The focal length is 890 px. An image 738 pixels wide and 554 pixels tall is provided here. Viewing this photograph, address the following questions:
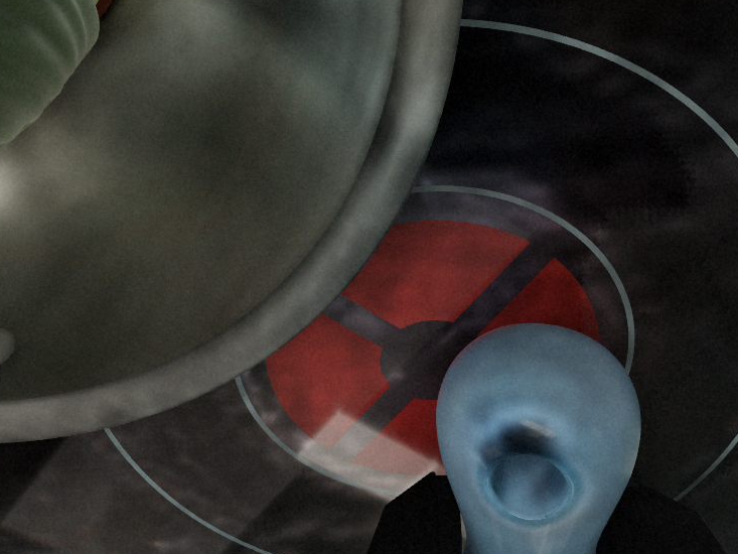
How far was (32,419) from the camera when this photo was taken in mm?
94

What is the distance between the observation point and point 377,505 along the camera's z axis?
0.157 m

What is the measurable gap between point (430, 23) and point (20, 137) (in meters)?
0.058

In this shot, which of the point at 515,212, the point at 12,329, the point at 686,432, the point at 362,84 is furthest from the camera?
the point at 686,432

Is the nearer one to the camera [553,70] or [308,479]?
[553,70]

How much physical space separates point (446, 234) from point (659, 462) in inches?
2.32

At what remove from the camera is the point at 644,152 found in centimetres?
11.6

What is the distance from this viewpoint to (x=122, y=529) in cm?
16.1

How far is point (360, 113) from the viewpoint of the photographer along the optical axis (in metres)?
0.079

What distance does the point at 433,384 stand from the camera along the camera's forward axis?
140 millimetres

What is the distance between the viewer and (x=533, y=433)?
0.093 meters

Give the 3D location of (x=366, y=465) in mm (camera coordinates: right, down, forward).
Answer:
(0, 31, 151)

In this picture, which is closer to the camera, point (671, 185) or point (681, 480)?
point (671, 185)

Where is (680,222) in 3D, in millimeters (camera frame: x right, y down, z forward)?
(43, -8, 122)

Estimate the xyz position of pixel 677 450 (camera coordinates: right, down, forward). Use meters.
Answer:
(0.051, 0.028, 0.148)

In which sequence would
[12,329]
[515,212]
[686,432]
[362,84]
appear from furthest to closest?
[686,432] > [515,212] > [12,329] > [362,84]

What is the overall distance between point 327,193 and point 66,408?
0.117 ft

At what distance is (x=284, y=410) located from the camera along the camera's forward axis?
14.4cm

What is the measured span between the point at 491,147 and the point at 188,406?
6.4cm

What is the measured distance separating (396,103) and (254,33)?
27 mm

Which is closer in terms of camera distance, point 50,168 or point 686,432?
point 50,168

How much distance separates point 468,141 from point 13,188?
5.6 centimetres

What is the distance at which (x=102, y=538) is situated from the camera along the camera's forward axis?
0.162 m
